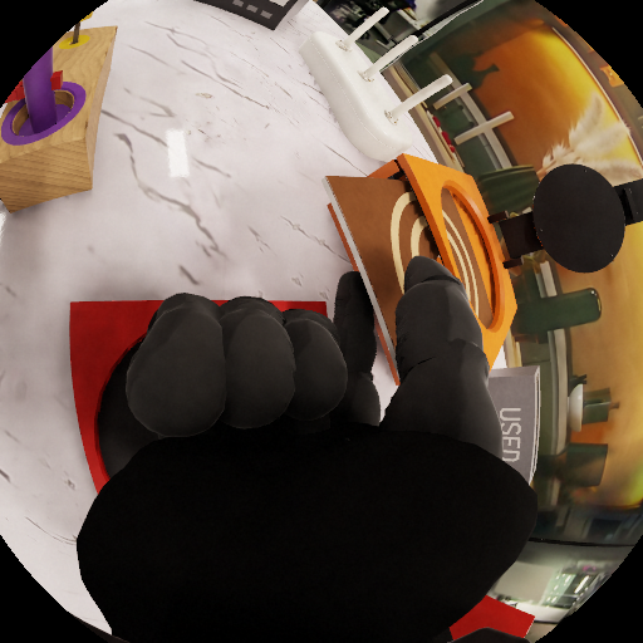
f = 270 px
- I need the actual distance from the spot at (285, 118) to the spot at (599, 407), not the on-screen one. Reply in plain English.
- That's roughly 88.6 cm.
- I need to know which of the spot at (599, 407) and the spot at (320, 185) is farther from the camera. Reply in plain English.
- The spot at (599, 407) is the farther one.
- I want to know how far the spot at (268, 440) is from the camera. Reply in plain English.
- 8.0 cm from the camera.
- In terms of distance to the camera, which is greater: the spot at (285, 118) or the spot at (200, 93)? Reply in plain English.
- I'd go with the spot at (285, 118).
